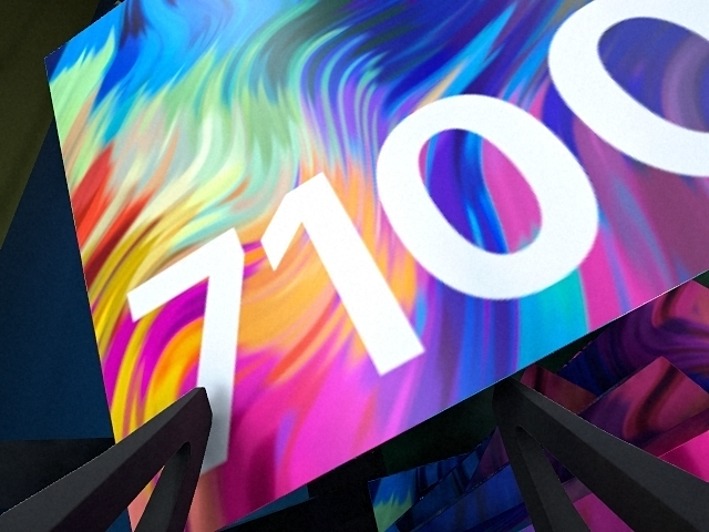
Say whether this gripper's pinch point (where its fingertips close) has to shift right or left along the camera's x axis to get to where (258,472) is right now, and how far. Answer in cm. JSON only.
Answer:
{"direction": "left", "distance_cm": 2.8}

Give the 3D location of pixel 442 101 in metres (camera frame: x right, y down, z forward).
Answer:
(0.031, -0.058, 0.116)

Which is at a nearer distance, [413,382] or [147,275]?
[413,382]

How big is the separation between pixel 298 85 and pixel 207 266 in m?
0.082

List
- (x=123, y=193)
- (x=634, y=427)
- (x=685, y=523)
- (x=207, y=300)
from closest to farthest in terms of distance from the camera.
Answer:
(x=685, y=523) → (x=207, y=300) → (x=123, y=193) → (x=634, y=427)

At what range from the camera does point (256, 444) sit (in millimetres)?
100

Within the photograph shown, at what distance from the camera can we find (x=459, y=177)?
0.107 metres

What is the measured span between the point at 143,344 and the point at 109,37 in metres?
0.175

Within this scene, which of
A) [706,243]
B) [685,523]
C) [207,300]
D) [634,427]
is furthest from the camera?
[634,427]

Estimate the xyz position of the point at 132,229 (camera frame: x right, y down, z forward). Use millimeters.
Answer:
(-93, -15, 137)

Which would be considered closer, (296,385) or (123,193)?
(296,385)

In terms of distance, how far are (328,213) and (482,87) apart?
6.9 cm

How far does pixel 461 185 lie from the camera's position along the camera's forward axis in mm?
106

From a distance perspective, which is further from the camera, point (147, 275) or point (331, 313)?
point (147, 275)

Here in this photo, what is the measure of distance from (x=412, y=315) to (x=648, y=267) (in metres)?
0.063

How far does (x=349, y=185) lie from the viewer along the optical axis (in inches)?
4.59

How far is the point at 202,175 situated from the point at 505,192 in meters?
0.115

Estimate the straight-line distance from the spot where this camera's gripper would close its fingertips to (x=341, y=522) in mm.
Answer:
545

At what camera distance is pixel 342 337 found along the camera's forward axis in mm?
102

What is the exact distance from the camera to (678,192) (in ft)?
0.295

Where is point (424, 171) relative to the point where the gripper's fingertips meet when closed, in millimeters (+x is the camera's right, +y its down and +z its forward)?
(24, -73, 5)

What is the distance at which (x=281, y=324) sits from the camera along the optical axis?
10.9 cm

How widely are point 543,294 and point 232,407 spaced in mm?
100

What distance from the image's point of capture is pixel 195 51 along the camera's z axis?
0.519 ft

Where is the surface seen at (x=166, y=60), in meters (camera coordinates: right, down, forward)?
(-0.092, -0.101, 0.162)

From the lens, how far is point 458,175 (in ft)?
0.352

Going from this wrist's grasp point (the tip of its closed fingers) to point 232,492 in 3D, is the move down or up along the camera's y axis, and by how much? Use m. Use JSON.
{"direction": "down", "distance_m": 0.026}
